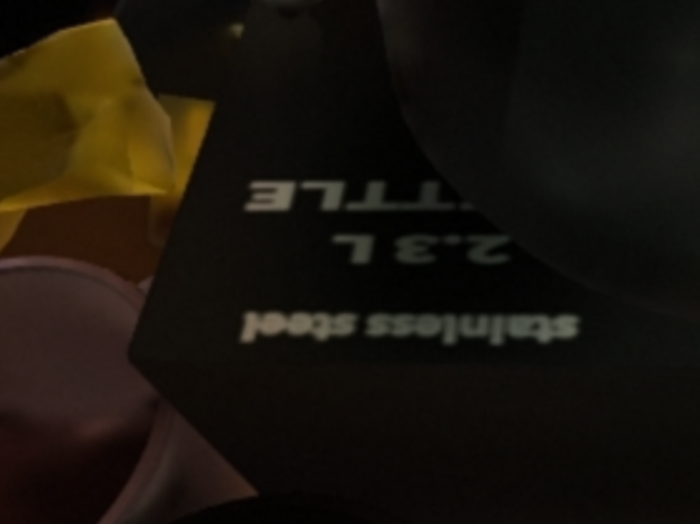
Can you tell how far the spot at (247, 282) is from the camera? 14.3 cm
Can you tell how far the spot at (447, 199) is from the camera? 14.4 cm
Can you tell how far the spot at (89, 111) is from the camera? 26.8 cm
